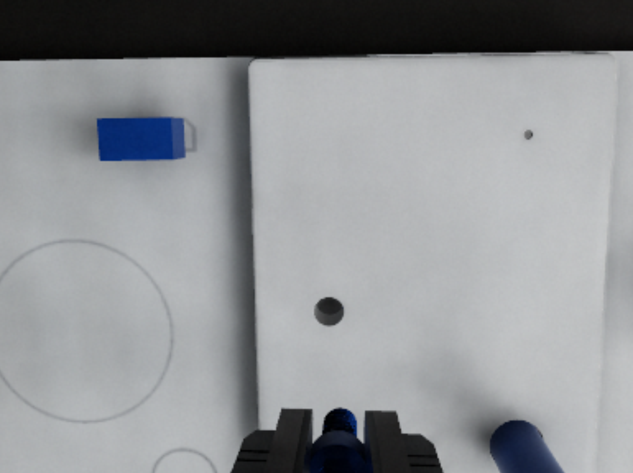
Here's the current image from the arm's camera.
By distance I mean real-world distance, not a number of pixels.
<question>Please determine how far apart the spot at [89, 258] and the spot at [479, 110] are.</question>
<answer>5.2 inches</answer>
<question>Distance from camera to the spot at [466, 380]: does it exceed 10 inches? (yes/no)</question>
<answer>no</answer>
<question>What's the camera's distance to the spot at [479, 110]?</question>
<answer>8.2 inches</answer>
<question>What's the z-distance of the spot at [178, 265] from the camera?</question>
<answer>9.2 inches</answer>
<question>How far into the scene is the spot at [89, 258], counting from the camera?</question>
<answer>9.2 inches</answer>
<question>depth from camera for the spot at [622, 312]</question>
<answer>9.0 inches</answer>
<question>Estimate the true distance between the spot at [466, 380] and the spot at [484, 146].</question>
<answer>2.8 inches</answer>
